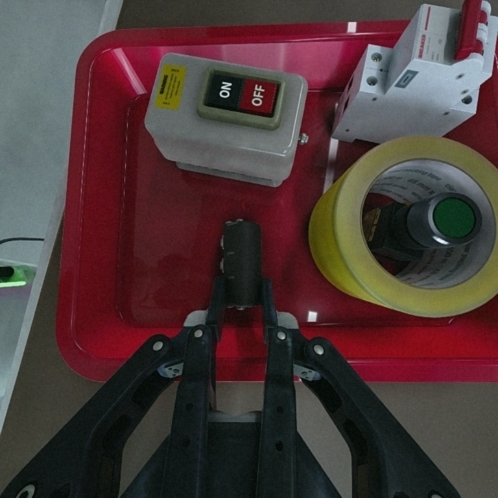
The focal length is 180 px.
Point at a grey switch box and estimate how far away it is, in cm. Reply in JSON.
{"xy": [237, 129], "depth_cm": 11.5}
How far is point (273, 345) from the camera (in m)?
0.087
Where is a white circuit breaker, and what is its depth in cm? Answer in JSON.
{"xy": [424, 87], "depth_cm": 11.1}
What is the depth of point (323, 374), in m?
0.079
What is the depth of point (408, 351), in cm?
12.7
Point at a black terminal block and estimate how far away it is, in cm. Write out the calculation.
Pixel: (241, 248)
Endpoints: (239, 218), (242, 309)
Size in pixels = √((242 - 239)² + (309 - 218)²) = 91 px
Actual size ≈ 6.3 cm
Depth = focal length × actual size / size in pixels = 180 × 6.3 / 91 = 12.5 cm
